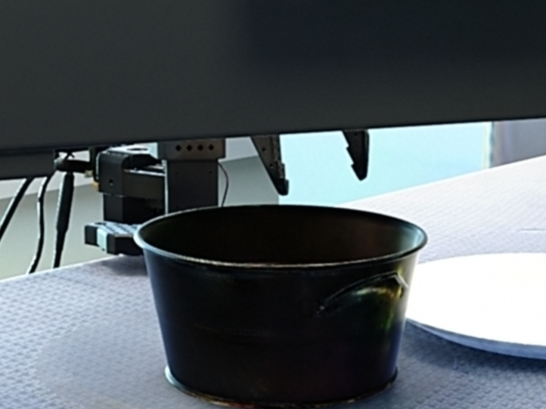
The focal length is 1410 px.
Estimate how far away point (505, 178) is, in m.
1.529
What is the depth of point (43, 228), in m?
1.147
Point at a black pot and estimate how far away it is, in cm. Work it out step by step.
Location: (274, 308)
Endpoints: (155, 306), (408, 306)
Span in pixels = 408 - 155 = 253 px
True span ≈ 14.4 cm
Distance from the camera = focal length · true span / span in pixels = 1410 · 14.4 / 253 = 80.3 cm
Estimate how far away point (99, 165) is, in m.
1.101
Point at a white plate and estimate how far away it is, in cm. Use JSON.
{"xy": [456, 310], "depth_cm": 99.6}
